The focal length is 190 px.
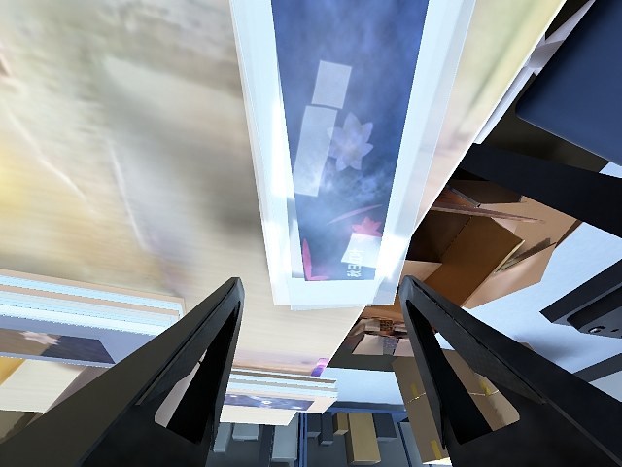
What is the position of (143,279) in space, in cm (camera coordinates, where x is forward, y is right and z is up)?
(16.6, -14.7, -4.0)

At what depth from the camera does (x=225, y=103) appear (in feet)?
0.307

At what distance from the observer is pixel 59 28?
79 mm

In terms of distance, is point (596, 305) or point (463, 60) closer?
point (463, 60)

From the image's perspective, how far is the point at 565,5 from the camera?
22.04 inches

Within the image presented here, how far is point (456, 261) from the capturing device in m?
0.670

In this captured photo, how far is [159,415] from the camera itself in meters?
0.192

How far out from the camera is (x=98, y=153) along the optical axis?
0.350ft

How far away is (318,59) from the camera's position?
6.5 centimetres

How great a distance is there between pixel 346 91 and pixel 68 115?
0.457ft

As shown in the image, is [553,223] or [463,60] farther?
[553,223]

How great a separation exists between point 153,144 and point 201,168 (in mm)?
26

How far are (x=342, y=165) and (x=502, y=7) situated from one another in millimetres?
87

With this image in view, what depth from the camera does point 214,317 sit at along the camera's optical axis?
0.225ft

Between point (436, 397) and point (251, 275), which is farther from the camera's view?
point (251, 275)

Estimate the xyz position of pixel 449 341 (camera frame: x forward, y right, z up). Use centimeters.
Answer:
(6.6, 4.8, -3.7)

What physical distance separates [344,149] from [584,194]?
28.0cm
